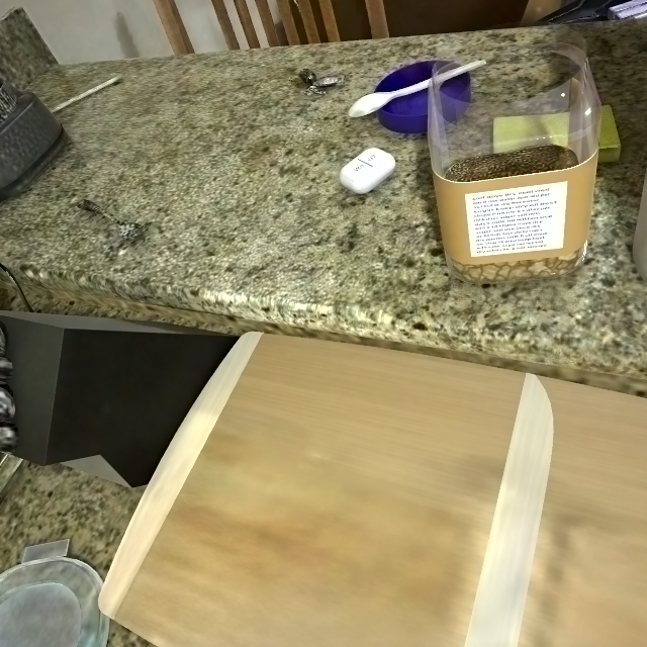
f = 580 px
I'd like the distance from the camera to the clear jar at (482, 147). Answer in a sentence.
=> Looking through the camera, the clear jar at (482, 147) is about 393 millimetres away.
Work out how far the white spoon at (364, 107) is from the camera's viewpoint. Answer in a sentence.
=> From the viewpoint of this photo, the white spoon at (364, 107) is 675 millimetres away.
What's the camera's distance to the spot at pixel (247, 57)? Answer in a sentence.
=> From the lens, the spot at pixel (247, 57) is about 901 millimetres away.
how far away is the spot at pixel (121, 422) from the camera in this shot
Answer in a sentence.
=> The camera sees the spot at pixel (121, 422) at a depth of 534 millimetres.
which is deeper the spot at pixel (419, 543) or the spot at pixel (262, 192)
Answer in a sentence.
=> Of the two, the spot at pixel (419, 543) and the spot at pixel (262, 192), the farther is the spot at pixel (262, 192).
